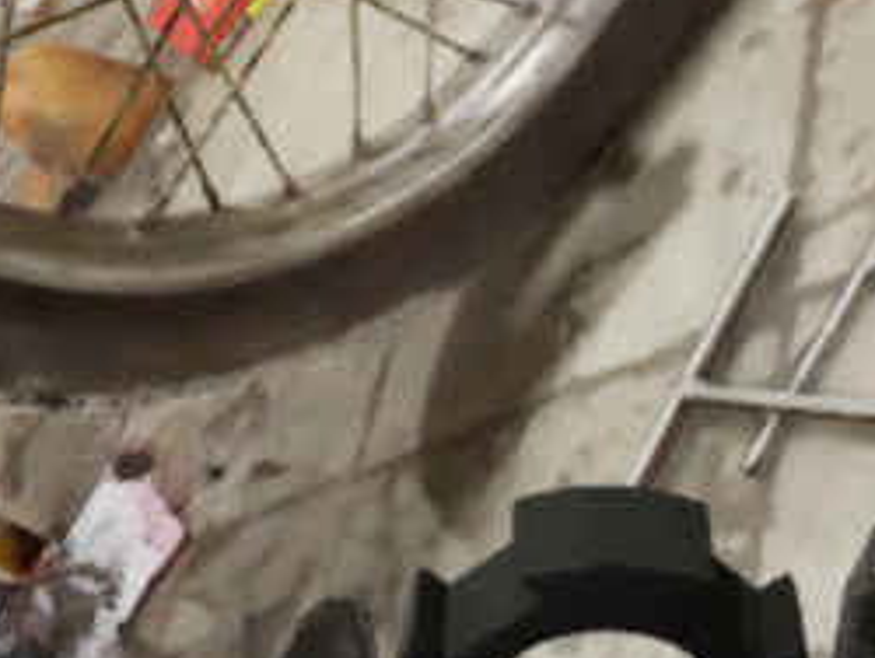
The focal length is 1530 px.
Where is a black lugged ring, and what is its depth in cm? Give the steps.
Location: (582, 586)
Opposite edges: (399, 654), (807, 654)
Span in pixels = 807 − 399 = 408 px
Actual span ≈ 2.4 cm
Depth = focal length × actual span / span in pixels = 1530 × 2.4 / 408 = 9.0 cm
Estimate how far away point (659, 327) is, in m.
0.692
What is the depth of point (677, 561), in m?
0.084
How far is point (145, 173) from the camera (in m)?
1.347
